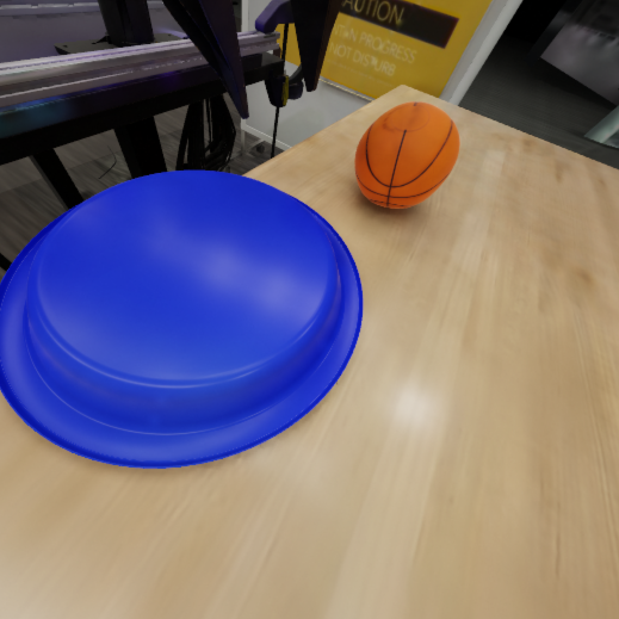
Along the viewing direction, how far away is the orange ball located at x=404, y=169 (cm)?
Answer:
19.6 centimetres.
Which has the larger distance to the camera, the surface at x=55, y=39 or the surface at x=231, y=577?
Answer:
The surface at x=55, y=39.
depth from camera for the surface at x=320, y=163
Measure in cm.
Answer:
27.1 centimetres.
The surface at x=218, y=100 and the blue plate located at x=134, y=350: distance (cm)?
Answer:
63.6 centimetres.
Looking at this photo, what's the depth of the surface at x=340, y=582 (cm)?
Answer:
11.5 centimetres.
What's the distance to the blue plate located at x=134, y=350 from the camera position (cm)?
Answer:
11.1 centimetres.
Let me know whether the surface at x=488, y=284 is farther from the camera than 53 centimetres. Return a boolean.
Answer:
False
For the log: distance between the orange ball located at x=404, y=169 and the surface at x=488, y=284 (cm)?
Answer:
12.2 centimetres.
